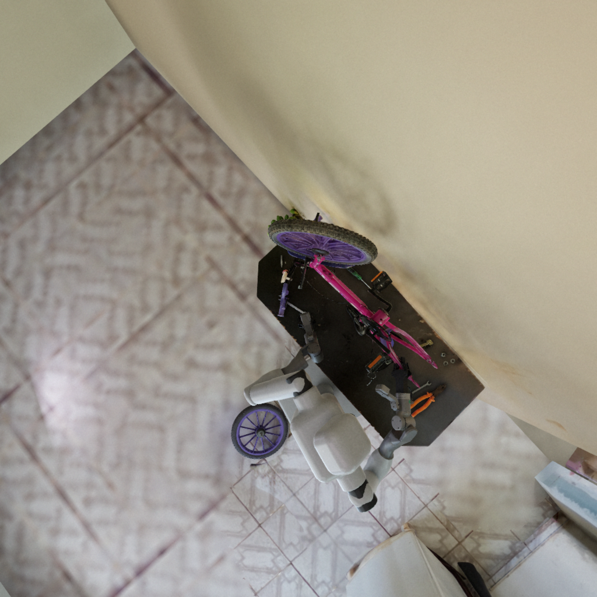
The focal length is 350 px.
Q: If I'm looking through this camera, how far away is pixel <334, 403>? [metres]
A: 1.29
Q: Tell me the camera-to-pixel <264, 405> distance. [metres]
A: 2.46
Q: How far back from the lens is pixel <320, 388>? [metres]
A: 2.12
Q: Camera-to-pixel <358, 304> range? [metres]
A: 1.54
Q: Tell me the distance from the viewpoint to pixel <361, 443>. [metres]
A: 1.10
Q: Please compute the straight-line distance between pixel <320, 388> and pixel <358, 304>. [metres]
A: 0.78
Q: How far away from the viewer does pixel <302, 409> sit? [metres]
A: 1.30
